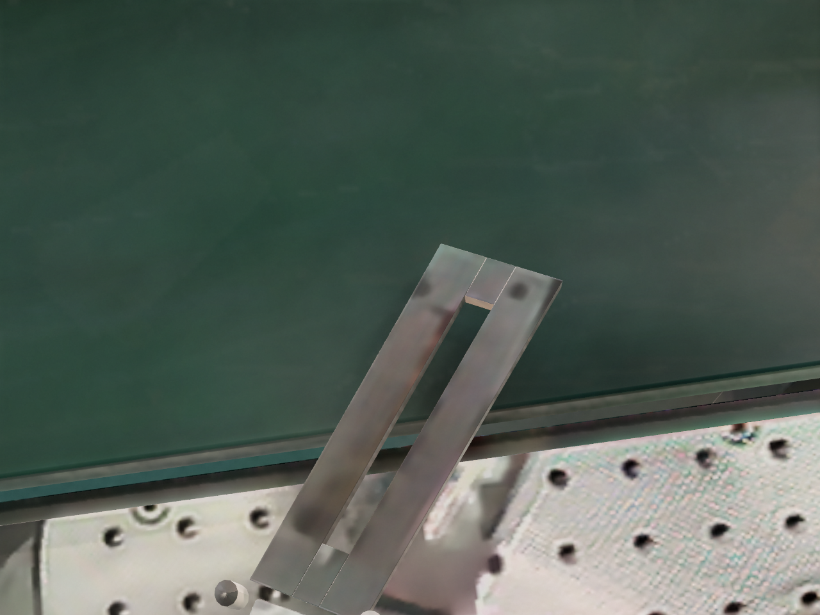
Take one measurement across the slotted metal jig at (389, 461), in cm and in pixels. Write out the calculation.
Actual size ≈ 12.1 cm
Edge pixels: (310, 604), (500, 261)
Size in the image = √((500 - 310)² + (604 - 261)²) = 392 px
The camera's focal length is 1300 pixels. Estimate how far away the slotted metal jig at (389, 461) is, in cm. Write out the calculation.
Distance = focal length × actual size / size in the image = 1300 × 12.1 / 392 = 40.1 cm
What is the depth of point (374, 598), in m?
0.39
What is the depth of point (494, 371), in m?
0.40
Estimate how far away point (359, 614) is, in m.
0.39
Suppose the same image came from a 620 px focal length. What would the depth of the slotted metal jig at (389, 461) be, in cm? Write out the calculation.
Distance = focal length × actual size / size in the image = 620 × 12.1 / 392 = 19.1 cm
